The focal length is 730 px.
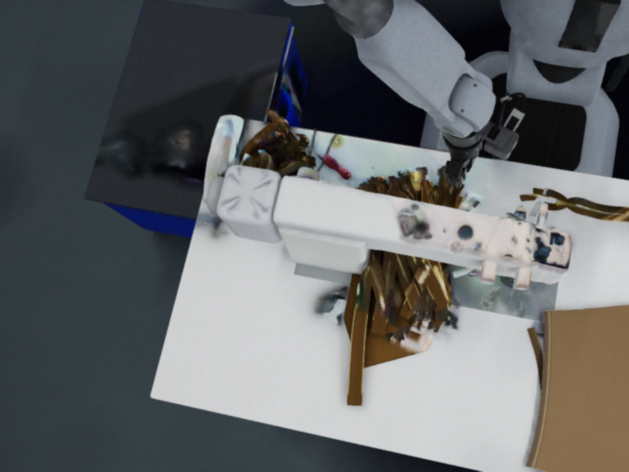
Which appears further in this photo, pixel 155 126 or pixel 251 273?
pixel 155 126

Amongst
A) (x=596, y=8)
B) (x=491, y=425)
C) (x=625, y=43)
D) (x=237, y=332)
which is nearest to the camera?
(x=596, y=8)

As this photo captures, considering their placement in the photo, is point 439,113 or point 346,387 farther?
point 346,387

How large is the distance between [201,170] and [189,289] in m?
0.510

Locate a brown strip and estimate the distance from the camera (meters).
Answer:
[412, 260], 1.418 meters

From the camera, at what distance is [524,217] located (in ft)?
3.905

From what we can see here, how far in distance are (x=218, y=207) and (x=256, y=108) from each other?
2.401 feet

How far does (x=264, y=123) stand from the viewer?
1.551 metres

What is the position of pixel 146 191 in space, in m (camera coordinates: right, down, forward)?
(-0.437, -0.116, 1.908)

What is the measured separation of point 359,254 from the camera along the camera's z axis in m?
1.296

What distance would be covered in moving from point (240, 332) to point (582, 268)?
0.674 metres

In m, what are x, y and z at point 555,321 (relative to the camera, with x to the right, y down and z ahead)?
(0.452, 0.161, 1.362)

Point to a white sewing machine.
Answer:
(513, 262)

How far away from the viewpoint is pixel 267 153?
1.463m

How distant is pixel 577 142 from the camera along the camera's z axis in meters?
1.898

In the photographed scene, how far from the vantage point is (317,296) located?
144.1 centimetres

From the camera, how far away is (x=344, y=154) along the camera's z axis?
151.1 cm

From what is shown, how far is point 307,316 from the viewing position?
56.43 inches

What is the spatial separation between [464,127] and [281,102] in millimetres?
992
